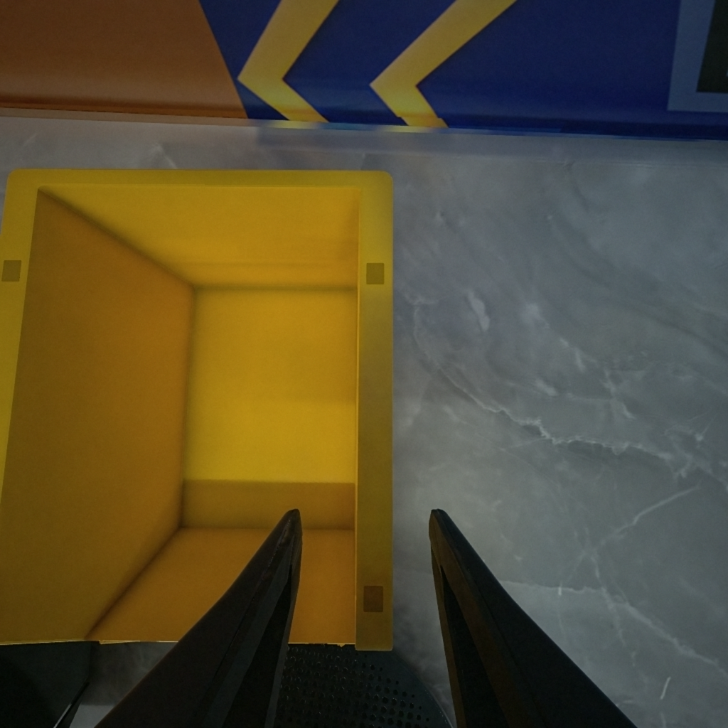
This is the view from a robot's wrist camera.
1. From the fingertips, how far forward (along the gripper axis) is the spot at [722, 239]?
Approximately 12.2 centimetres.
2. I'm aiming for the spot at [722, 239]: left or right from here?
From what I can see, right.
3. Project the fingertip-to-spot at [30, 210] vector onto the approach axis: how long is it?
Something like 3.1 centimetres.
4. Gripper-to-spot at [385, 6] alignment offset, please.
Needs 0.9 centimetres right and 19.7 centimetres up to point at the spot at [385, 6].
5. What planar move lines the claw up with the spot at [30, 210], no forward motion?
I'd say 10.4 centimetres left and 9.8 centimetres up.
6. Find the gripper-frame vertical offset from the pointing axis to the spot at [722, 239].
Should be 9.1 centimetres up.
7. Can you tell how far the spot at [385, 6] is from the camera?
13.7 centimetres or so.
